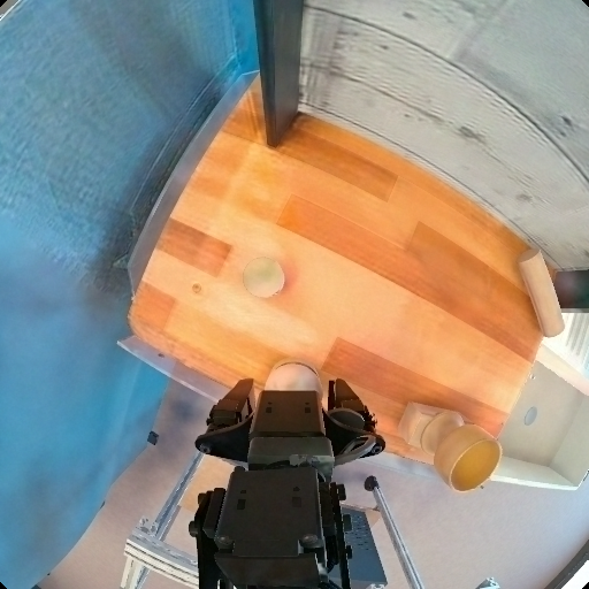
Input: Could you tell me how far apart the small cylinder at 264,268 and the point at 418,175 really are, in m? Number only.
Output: 0.162
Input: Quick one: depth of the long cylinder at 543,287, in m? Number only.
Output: 0.197
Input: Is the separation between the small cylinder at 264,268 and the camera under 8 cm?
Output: No
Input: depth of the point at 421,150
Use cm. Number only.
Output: 19.7
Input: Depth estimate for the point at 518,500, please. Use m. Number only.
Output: 0.783
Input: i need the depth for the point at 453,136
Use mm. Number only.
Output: 160
